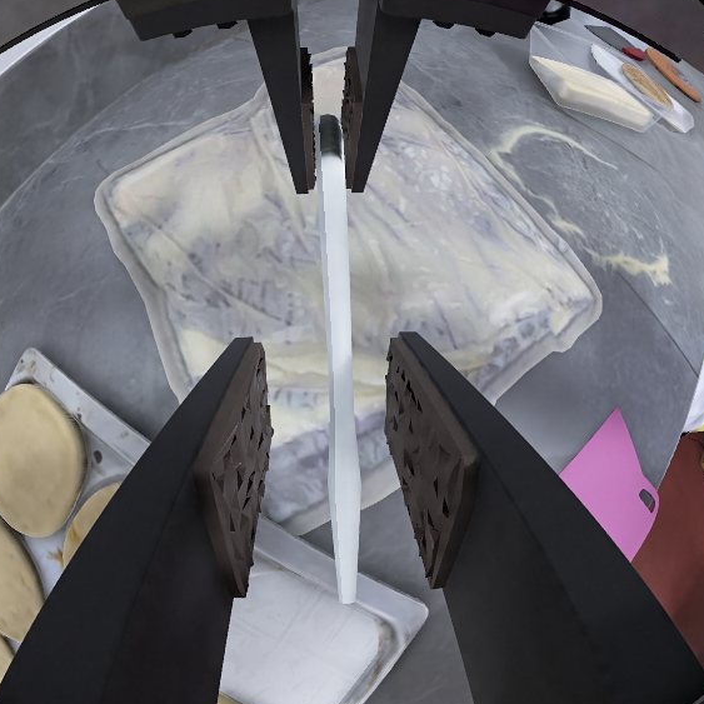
Query: How far is the spot at pixel (679, 364) from me, looking through this camera, in meters?
Result: ~0.237 m
Query: Which is closer to where the photo was taken from, the spot at pixel (488, 413) or the long white utensil @ (325, 139)?
Result: the spot at pixel (488, 413)
Query: Guess how far the spot at pixel (402, 444) is from the lens. Report lengths in meters.
Result: ~0.067 m
Query: Tell me if the spot at pixel (203, 392) is nearer to the camera than 0.1 m.
Result: yep
Query: Give me the depth of the spot at pixel (345, 224). Report lengths in meters.
Result: ~0.099 m
Query: i need the depth for the spot at pixel (20, 194)
Report lengths in meters.
Result: ~0.241 m
Query: If I'm looking through this camera, how far away is the spot at pixel (91, 96), in meters?
Result: ~0.242 m
Query: Tell me the distance between the spot at pixel (679, 364) and the spot at pixel (203, 392). Report lengths in meters.
Result: ~0.357 m
